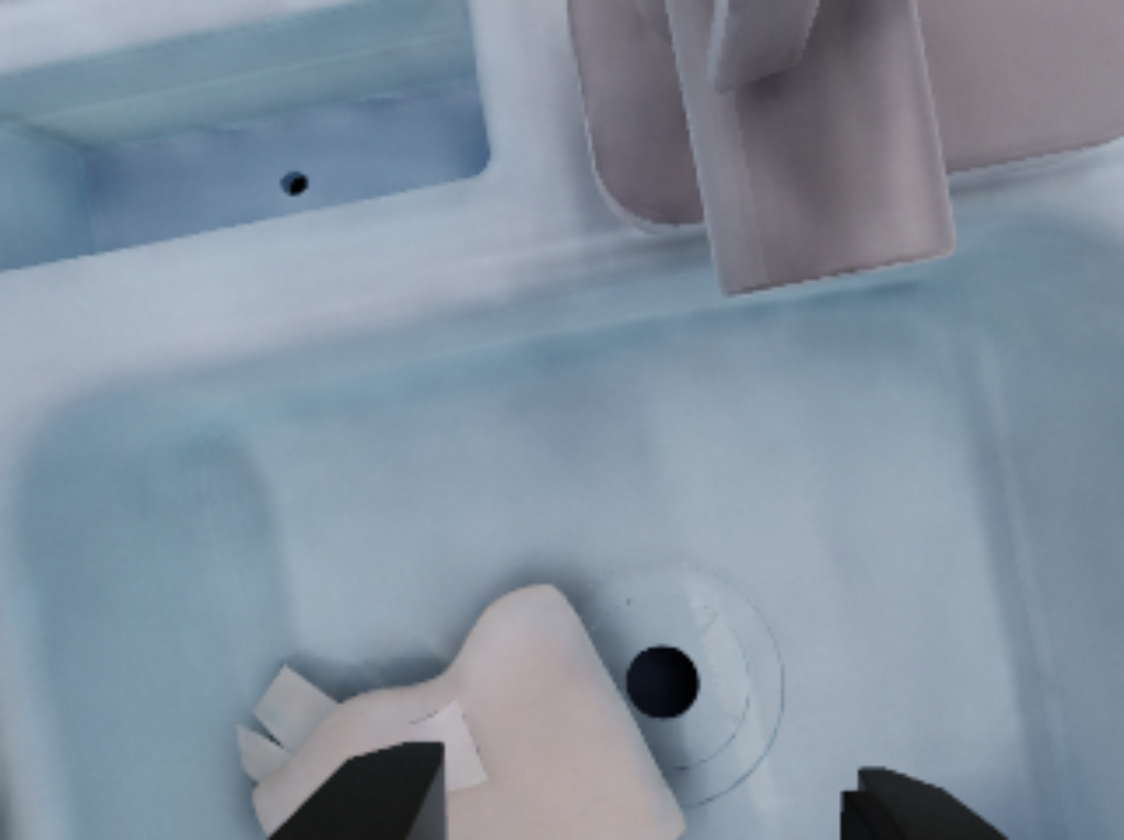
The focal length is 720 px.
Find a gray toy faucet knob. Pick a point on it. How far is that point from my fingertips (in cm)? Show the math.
Where the fingertips would meet: at (640, 837), depth ≈ 9.6 cm
Gray toy faucet knob: at (810, 71), depth ≈ 6.7 cm
Forward = object depth - fingertip depth = 6.7 - 9.6 = -2.9 cm
Right of the fingertips ≈ 1.4 cm
Down from the fingertips ≈ -9.0 cm
Straight-line distance = √(forward² + right² + down²) = √((-2.9)² + 1.4² + (-9.0)²) = 9.6 cm
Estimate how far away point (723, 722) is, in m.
0.180
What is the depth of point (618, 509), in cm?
17.7
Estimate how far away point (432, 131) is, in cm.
15.8
